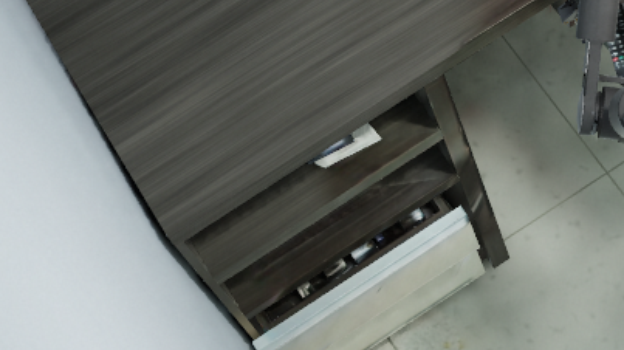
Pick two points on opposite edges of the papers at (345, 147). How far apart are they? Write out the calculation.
True span: about 11.6 cm
Opposite edges: (317, 165), (374, 130)
Span in the image = sqrt((374 - 317)^2 + (165 - 130)^2) = 67 px
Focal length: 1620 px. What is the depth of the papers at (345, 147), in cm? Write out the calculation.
Distance from the camera = focal length * true span / span in the image = 1620 * 11.6 / 67 = 280.5 cm
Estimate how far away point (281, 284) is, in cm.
294.0
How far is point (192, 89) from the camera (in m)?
2.694
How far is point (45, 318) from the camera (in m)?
1.310
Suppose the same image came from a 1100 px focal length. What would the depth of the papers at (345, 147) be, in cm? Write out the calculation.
Distance from the camera = focal length * true span / span in the image = 1100 * 11.6 / 67 = 190.4 cm
